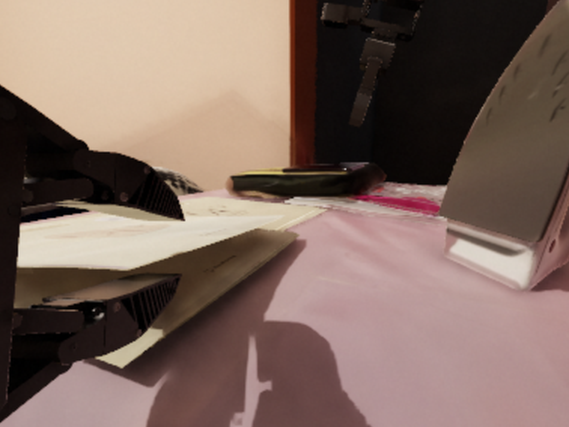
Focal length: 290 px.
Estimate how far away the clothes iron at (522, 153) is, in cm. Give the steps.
Real span ~ 24.1 cm
Edges: (514, 288), (531, 33)
Apparent span = sqrt((531 - 514)**2 + (288 - 33)**2) = 256 px
Distance from the camera = focal length * real span / apparent span = 290 * 24.1 / 256 = 27.3 cm
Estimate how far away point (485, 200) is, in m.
0.283
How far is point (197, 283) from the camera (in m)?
0.237
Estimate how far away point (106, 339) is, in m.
0.115
